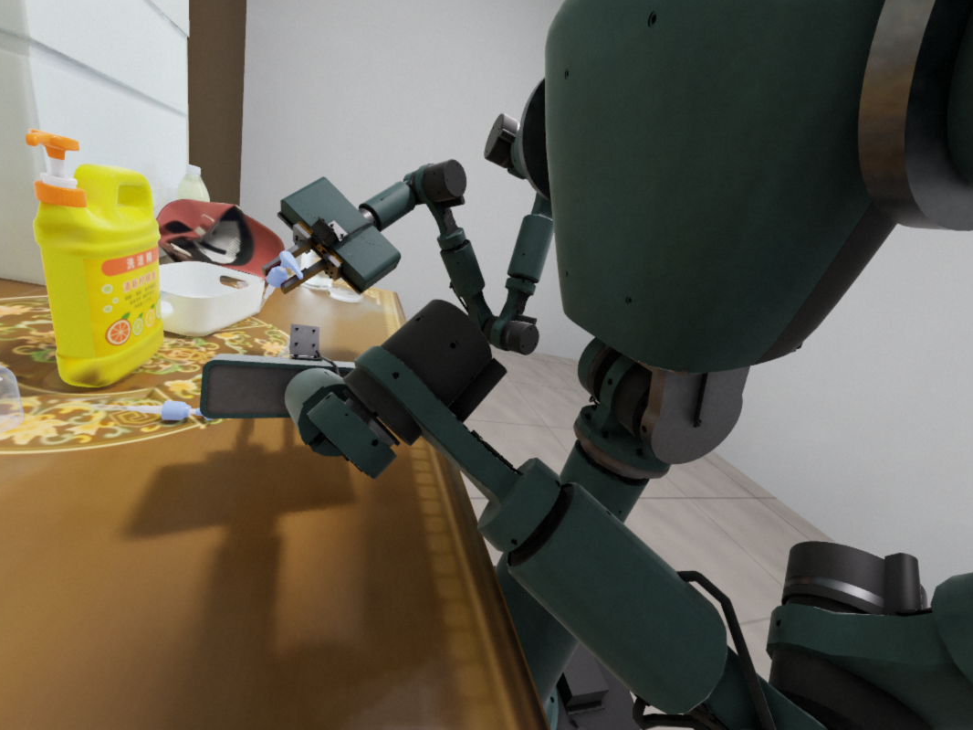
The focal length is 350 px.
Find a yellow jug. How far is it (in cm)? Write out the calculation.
Location: (94, 297)
Edges: (84, 163), (122, 378)
Size in the image = √((122 − 84)² + (378 − 163)²) = 218 px
True size ≈ 22.7 cm
Distance = focal length × true size / size in the image = 350 × 22.7 / 218 = 36.4 cm
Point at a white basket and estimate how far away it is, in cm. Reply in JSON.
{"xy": [193, 300], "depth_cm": 52.9}
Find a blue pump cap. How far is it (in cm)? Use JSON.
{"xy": [173, 414], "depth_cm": 37.7}
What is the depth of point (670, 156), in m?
0.231
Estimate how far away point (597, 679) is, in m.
0.684
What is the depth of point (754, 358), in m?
0.284
